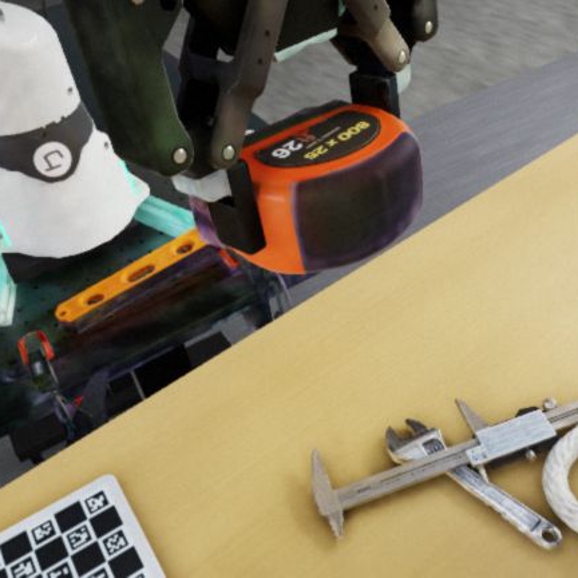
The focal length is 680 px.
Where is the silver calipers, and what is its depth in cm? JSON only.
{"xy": [522, 431], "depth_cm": 51.1}
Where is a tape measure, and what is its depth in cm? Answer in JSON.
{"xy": [308, 163], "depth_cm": 24.6}
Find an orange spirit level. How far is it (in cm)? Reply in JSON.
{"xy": [134, 285], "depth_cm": 70.9}
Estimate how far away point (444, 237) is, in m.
0.723
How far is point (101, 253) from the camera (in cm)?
79.1
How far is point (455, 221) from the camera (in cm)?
74.3
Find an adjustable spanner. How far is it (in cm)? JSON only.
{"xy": [518, 513], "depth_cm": 47.2}
